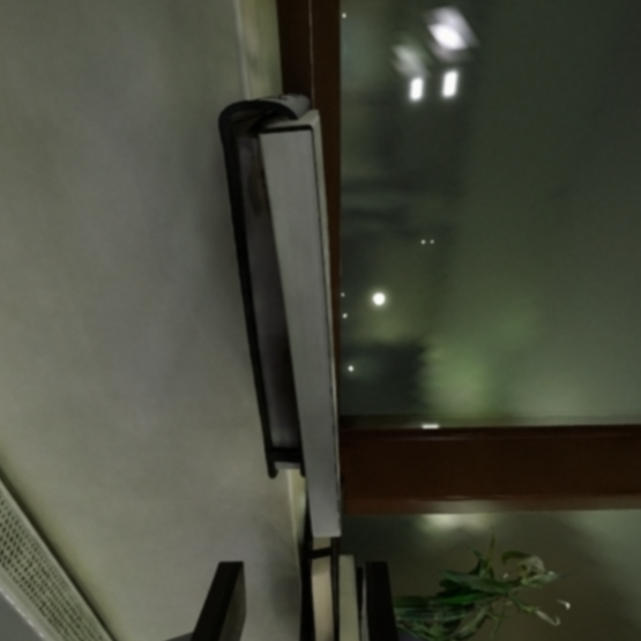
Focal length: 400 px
range to the book at (x=295, y=240) (cm) ... 8.8
the bamboo plant at (x=414, y=606) observed depth (cm) ... 46.8
the point at (x=273, y=341) depth estimate (cm) ... 13.7
